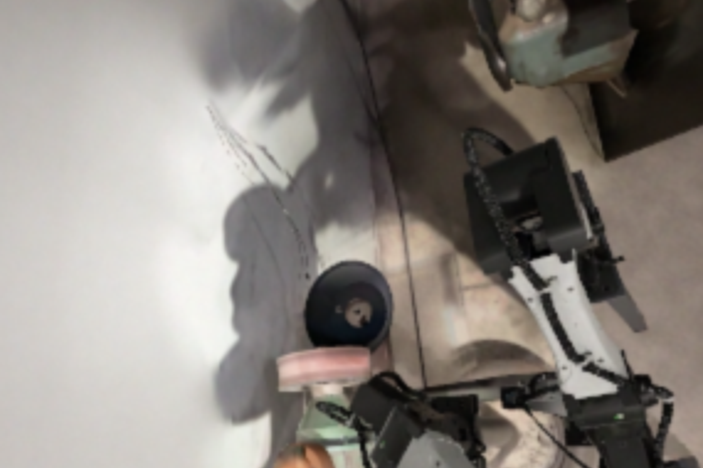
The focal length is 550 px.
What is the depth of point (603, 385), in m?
0.548
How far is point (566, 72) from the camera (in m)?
1.519
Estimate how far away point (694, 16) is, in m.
1.892
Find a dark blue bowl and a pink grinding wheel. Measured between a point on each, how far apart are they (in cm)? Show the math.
Dark blue bowl: at (356, 277), depth ≈ 105.9 cm
Pink grinding wheel: at (341, 370), depth ≈ 84.3 cm
Gap in the image plane ≈ 14.7 cm
Depth gap = 105.9 − 84.3 = 21.6 cm
Total distance = √(gap in the image plane² + depth gap²) = √(14.7² + 21.6²) = 26.1 cm
